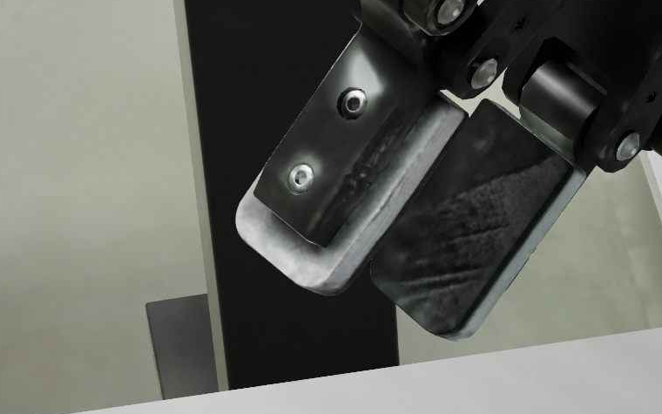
camera-to-pixel (472,215) distance:
22.4 in.
true distance pixel (417,257) to pixel (577,207):
49.9 in.
depth at pixel (577,207):
72.3 in.
straight-line distance pixel (307,345) to pixel (557,61):
25.2 in.
spatial distance pixel (418,267) to pixel (472,215):
0.5 in.
